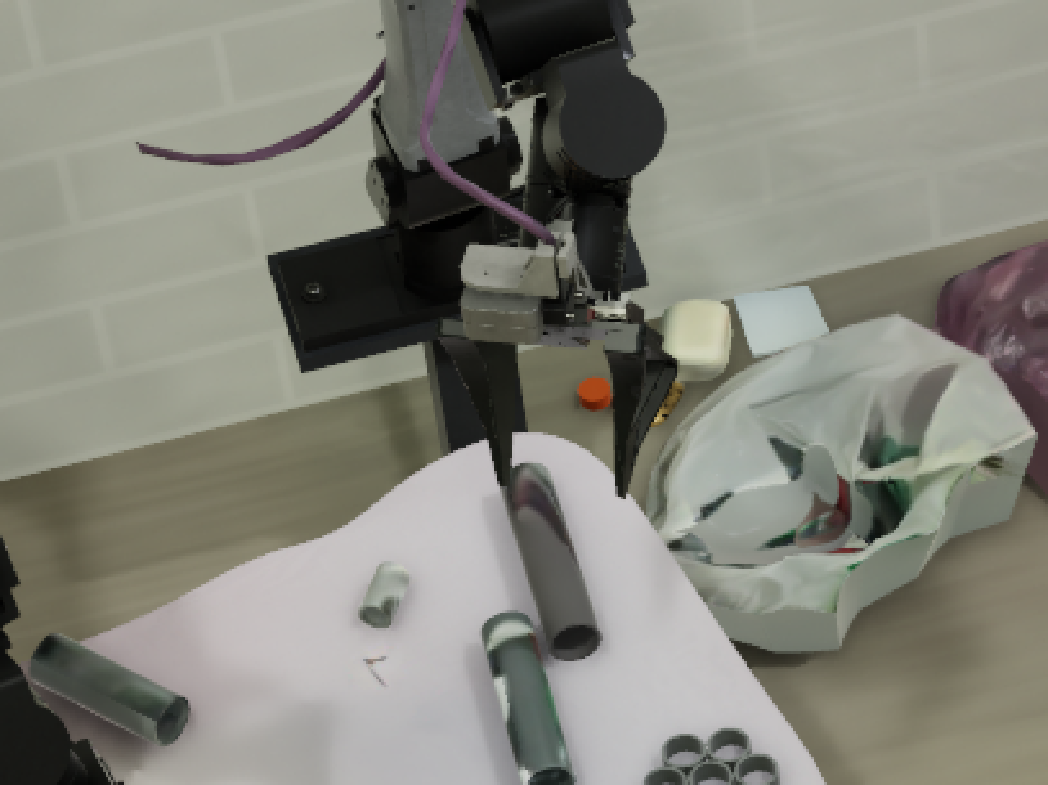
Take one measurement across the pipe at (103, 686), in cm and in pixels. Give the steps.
Physical span ≈ 10.1 cm
Endpoints: (34, 651), (183, 728)
Apparent span = √((183 − 34)² + (728 − 651)²) = 168 px
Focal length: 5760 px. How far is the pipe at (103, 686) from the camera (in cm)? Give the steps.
Depth = focal length × physical span ÷ apparent span = 5760 × 10.1 ÷ 168 = 346.3 cm
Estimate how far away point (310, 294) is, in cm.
360.6
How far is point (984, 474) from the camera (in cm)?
376.1
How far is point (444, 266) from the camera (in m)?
3.580
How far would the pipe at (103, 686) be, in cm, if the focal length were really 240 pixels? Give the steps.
Depth = focal length × physical span ÷ apparent span = 240 × 10.1 ÷ 168 = 14.4 cm
